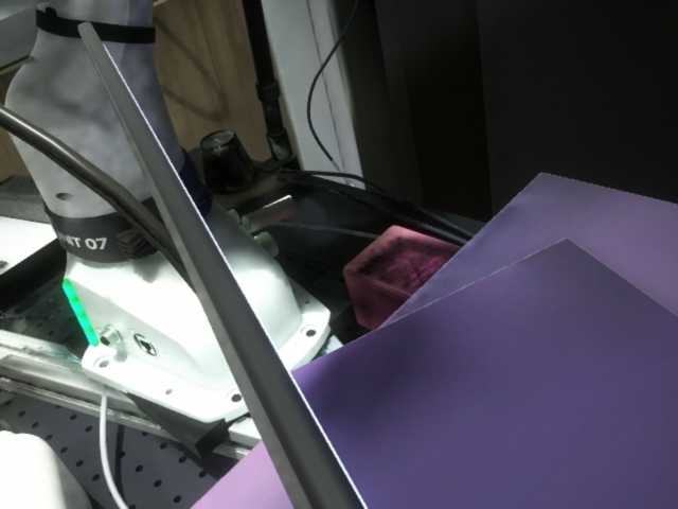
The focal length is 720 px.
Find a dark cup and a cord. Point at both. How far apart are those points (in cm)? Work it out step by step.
Dark cup: pixel (218, 156), depth ≈ 88.2 cm
Cord: pixel (445, 222), depth ≈ 73.7 cm
Difference across the image ≈ 27.1 cm
Depth difference = 88.2 - 73.7 = 14.5 cm
Straight-line distance = sqrt(difference across the image^2 + depth difference^2) = sqrt(27.1^2 + 14.5^2) = 30.7 cm
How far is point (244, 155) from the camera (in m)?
0.902
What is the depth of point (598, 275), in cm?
44.6
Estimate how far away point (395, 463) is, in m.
0.369
